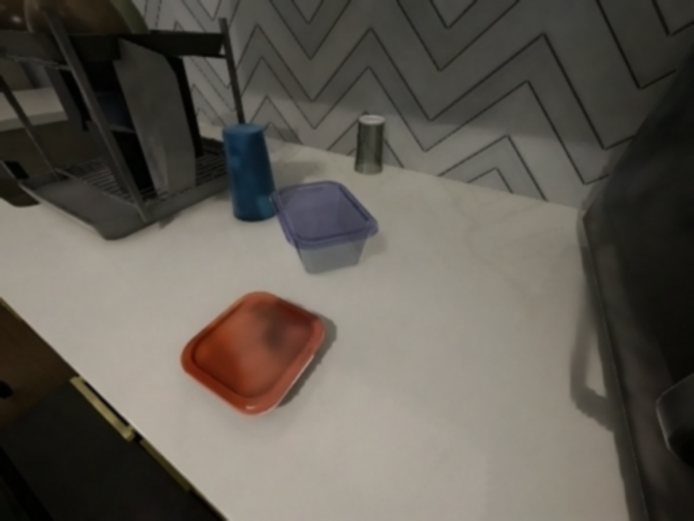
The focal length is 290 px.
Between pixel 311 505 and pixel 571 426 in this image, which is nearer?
pixel 311 505

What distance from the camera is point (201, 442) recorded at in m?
0.224

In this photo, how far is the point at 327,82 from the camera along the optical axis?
0.656 m

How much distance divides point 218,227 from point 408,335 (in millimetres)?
341

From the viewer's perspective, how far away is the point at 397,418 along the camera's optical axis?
24.1cm

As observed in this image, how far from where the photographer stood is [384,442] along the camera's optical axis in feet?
0.744

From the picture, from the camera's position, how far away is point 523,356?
290mm

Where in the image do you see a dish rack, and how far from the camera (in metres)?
(136, 61), 0.337 metres

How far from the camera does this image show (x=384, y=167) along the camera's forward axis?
2.215 feet

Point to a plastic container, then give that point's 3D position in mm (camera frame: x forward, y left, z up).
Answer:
[316, 261], at (351, 37, -1)

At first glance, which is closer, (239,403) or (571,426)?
(239,403)

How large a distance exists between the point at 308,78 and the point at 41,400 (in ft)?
5.072

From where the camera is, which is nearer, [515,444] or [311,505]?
[311,505]

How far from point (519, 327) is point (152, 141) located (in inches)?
21.09

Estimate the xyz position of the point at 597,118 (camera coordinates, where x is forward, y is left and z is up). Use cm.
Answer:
(46.0, -40.1, 22.7)

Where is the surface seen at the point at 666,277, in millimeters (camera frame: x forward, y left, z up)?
(231, -258, -14)

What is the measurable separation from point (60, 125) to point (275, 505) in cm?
146.1

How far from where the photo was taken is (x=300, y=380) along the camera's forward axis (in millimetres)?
265

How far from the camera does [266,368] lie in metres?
0.240
